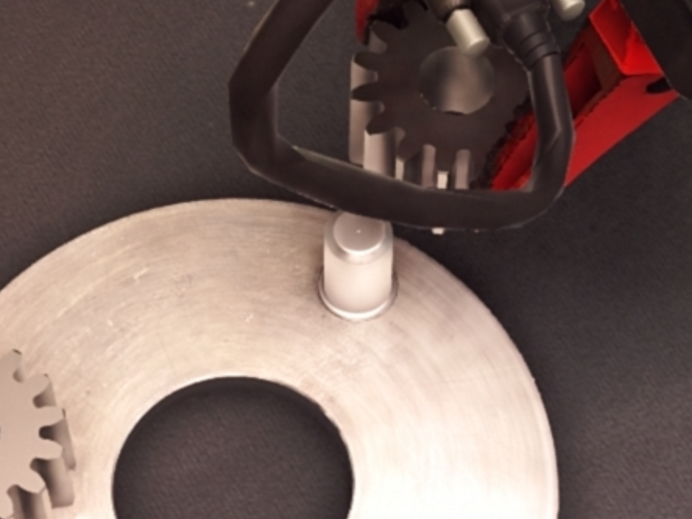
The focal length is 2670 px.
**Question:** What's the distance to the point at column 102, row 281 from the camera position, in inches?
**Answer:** It's about 23.0 inches away.

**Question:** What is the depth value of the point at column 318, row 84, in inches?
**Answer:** 24.3 inches, roughly.

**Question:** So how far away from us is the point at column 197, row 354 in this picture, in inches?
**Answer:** About 22.7 inches from the camera.

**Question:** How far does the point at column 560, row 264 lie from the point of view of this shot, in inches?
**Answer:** 23.5 inches from the camera.

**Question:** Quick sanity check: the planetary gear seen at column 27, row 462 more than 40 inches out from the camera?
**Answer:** No

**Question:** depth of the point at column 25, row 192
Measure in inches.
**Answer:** The point at column 25, row 192 sits about 23.8 inches away.

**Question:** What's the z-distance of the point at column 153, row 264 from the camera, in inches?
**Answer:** Around 23.1 inches.

